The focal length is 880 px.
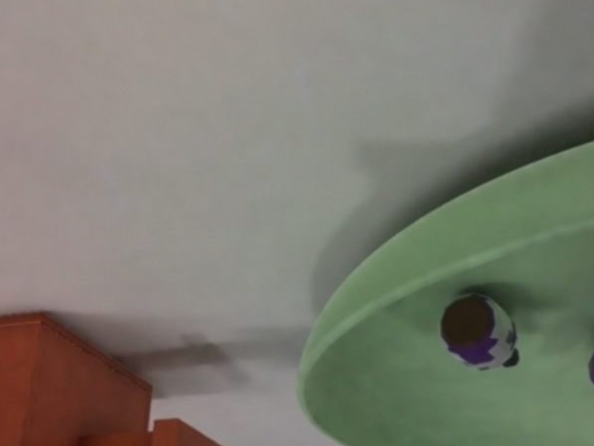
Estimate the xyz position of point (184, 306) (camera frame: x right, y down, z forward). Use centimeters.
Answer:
(-2.9, 2.1, 22.4)

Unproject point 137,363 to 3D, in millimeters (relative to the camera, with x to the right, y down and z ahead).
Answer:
(-48, 42, 264)

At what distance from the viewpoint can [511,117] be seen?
14.8cm

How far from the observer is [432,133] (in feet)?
0.501

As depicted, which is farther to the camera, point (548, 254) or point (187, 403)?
point (187, 403)

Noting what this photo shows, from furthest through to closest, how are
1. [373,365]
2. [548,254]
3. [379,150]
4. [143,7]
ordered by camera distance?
1. [373,365]
2. [548,254]
3. [379,150]
4. [143,7]

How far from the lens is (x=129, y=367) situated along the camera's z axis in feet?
0.878

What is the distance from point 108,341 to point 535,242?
15.4 cm

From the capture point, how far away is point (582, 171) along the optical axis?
127 mm

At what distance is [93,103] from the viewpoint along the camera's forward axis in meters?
0.148

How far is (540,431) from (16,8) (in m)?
0.209

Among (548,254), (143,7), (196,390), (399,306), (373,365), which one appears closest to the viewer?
(143,7)

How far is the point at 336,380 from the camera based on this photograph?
0.219 meters

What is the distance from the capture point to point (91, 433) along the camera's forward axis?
243mm

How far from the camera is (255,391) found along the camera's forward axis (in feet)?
0.941

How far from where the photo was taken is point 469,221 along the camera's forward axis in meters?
0.137

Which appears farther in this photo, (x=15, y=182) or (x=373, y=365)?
(x=373, y=365)

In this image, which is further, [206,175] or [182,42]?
[206,175]

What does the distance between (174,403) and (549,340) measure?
0.437 feet

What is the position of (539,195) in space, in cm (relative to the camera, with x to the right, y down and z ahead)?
(3.6, -0.4, 12.9)

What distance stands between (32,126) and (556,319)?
5.26 inches

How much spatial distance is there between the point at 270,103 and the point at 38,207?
6.1 centimetres
